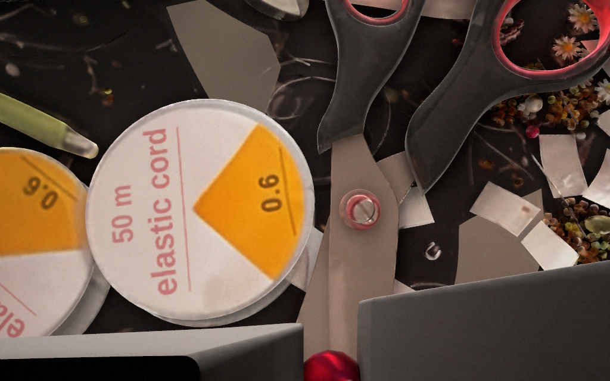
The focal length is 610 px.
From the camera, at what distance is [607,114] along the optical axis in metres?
0.186

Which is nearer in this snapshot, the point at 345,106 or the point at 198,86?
the point at 345,106

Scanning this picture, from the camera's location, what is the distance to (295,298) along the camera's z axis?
17.5cm

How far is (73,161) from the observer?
19.3 cm

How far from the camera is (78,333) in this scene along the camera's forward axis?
17.4 centimetres

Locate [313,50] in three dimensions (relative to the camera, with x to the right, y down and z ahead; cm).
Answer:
(0.3, -4.6, 20.2)

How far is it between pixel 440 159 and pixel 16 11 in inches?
6.09

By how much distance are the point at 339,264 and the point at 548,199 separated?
0.067 metres

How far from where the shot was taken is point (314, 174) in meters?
0.187

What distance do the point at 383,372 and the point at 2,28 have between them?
0.203 metres

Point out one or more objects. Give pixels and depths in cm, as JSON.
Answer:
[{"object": "elastic cord spool", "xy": [205, 169], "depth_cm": 17.4}, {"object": "daisy", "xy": [585, 21], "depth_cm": 19.6}, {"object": "paper scrap", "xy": [509, 209], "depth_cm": 17.7}, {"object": "black handled scissors", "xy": [367, 247], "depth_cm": 16.8}, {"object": "grey-brown flat scrap", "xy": [218, 78], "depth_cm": 19.7}]

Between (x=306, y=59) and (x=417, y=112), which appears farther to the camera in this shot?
(x=306, y=59)

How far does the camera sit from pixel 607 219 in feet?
0.559

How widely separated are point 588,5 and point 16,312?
0.195 meters

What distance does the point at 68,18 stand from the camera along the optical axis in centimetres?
21.1

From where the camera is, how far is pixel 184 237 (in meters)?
0.167

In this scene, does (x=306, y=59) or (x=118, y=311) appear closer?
(x=118, y=311)

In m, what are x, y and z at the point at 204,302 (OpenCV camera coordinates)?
(-0.027, 0.030, 0.161)
